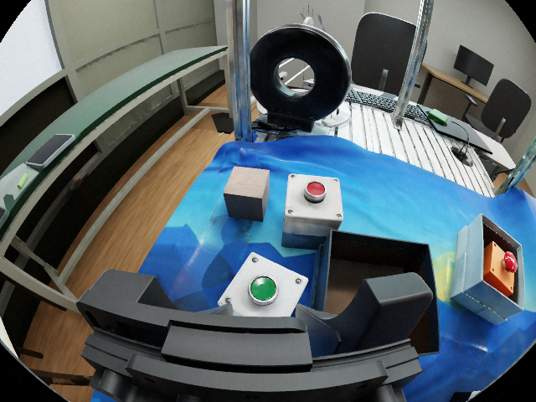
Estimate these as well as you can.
What is the forward (approach-axis) distance from the jaw tips to the open box seen at <473, 269>?
(a) 0.048 m (b) 0.034 m (c) 0.070 m
Answer: a
how far in front of the tool tip is the surface at <408, 223>, along the approach
(a) 0.398 m (b) 0.189 m
Answer: b
How far are you from the surface at <291, 52>? Measure from the fingertips.
(a) 0.450 m (b) 0.218 m
Answer: a
The block: how far in front of the fingers, along the direction the hand points?
(a) 0.323 m (b) 0.173 m
Answer: b
Distance, please: fingertips to the box seen at <461, 260>.
(a) 0.358 m (b) 0.553 m
Answer: a
Determine if the open box seen at <473, 269> is positioned left of the end effector.
(a) Yes (b) No
Answer: b
